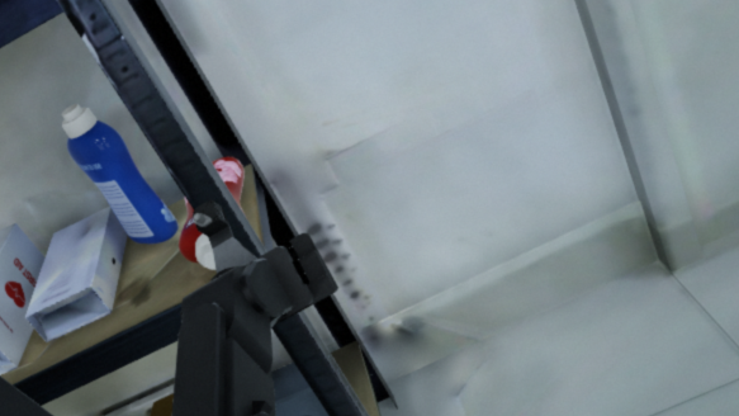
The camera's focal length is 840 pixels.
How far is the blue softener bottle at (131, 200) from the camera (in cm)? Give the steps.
Real size ~ 19.8 cm
Edges: (86, 132), (160, 243)
Size in pixels = sqrt((160 - 86)**2 + (243 - 132)**2) = 133 px
Distance = focal length * real size / size in pixels = 840 * 19.8 / 133 = 125.1 cm
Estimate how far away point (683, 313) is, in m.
1.407
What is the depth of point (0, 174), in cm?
134.0
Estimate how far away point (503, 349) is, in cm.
154.2
